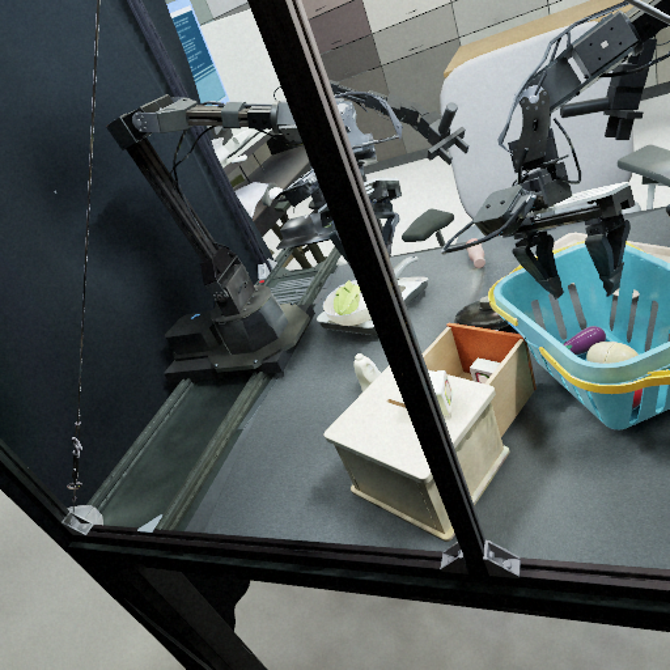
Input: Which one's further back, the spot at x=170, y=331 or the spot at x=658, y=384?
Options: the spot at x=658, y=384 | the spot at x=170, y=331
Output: the spot at x=170, y=331
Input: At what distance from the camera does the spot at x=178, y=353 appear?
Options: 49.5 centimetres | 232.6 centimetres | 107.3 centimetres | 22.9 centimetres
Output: 107.3 centimetres
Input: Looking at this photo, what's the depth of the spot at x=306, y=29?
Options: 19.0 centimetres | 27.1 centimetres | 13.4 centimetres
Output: 27.1 centimetres
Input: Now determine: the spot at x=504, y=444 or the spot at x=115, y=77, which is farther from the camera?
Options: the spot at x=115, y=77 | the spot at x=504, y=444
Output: the spot at x=115, y=77
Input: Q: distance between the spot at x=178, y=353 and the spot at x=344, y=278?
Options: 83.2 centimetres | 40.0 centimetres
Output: 40.0 centimetres
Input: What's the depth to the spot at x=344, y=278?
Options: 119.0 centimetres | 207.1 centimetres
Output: 119.0 centimetres
